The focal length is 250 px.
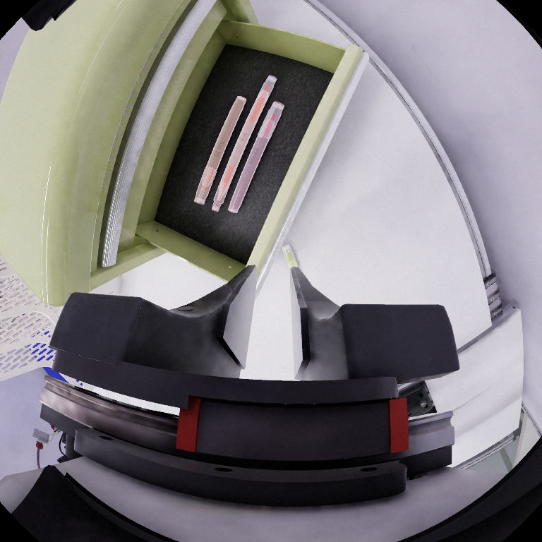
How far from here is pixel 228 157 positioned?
0.768 feet

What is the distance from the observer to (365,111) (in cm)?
21.3

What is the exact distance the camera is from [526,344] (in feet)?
0.780

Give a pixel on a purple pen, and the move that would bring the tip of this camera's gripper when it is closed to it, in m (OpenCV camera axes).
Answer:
(243, 181), offset (-0.028, -0.083, 0.084)

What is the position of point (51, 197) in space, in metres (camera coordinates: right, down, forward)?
(-0.123, -0.041, 0.094)

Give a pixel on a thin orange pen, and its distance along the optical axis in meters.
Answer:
(240,142), 0.217 meters

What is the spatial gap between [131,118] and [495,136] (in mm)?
320

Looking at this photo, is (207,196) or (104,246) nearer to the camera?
(104,246)

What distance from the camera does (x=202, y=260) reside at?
235 millimetres

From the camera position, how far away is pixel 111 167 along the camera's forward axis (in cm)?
12.7

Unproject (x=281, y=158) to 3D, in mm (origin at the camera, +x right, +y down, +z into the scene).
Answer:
(11, -112, 226)

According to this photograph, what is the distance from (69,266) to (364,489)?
18.0 centimetres

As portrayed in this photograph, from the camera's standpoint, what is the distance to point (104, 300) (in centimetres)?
3.6

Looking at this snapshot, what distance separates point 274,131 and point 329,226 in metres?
0.117

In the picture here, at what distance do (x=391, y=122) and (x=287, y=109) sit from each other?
114mm

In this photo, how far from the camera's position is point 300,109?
20.6cm

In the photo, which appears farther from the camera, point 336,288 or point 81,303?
point 336,288

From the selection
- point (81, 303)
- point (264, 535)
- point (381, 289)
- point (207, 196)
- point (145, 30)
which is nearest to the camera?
point (264, 535)

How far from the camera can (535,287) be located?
184mm

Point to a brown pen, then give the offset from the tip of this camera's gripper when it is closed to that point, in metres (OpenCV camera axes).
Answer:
(226,127), offset (-0.046, -0.138, 0.069)
